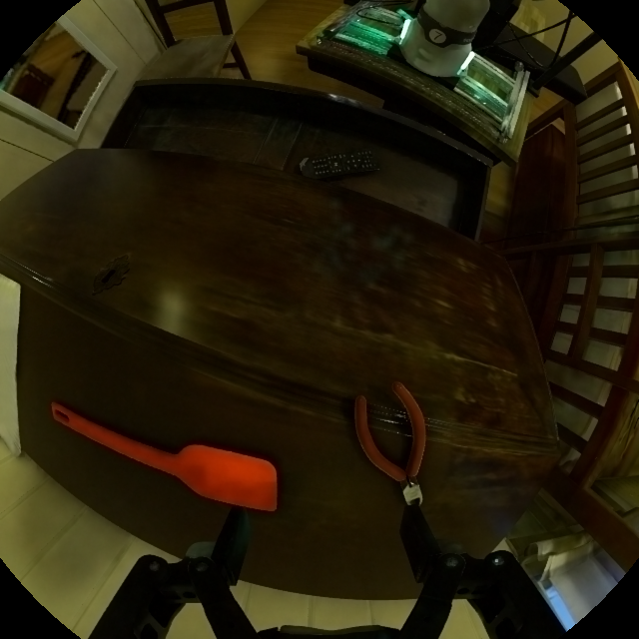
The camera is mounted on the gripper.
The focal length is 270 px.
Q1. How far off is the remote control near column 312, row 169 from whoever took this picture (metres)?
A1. 0.496 metres.

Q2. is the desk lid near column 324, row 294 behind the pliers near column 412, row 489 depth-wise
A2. Yep.

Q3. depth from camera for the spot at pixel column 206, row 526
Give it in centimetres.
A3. 20.4 centimetres.

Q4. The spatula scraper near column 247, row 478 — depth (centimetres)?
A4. 18.5 centimetres.

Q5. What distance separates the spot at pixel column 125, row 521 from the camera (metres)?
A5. 0.209 metres.

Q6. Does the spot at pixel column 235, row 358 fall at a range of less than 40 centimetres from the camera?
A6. Yep.

